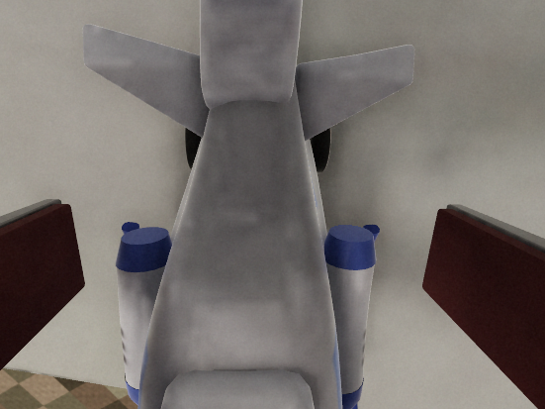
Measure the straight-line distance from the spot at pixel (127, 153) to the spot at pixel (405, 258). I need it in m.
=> I'd say 0.139 m.
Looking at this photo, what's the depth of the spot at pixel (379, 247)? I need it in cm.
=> I'd estimate 14.3 cm.
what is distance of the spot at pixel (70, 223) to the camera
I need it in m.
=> I'd say 0.069 m.
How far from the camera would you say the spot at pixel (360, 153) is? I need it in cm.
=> The depth is 12.9 cm.
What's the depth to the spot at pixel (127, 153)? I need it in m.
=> Maybe 0.123 m.
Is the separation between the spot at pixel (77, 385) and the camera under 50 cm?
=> no
